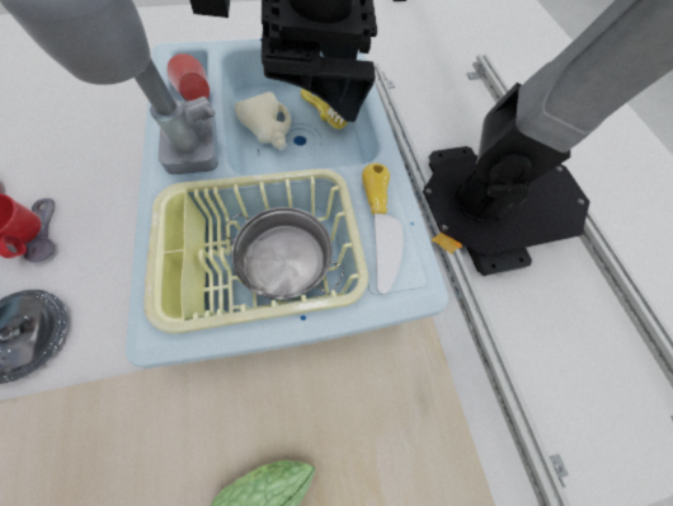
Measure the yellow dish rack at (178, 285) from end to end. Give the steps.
Actual size: about 18.5 cm
Edges: (146, 263), (357, 228)
Apparent size = sqrt((357 - 146)^2 + (263 - 228)^2) = 214 px
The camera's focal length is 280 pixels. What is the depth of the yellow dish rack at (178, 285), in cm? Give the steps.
Depth = focal length * actual size / apparent size = 280 * 18.5 / 214 = 24.2 cm
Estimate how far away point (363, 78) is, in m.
0.26
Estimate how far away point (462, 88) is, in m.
0.51
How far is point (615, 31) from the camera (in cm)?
18.7
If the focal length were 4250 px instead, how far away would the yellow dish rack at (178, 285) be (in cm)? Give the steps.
Depth = focal length * actual size / apparent size = 4250 * 18.5 / 214 = 367.4 cm
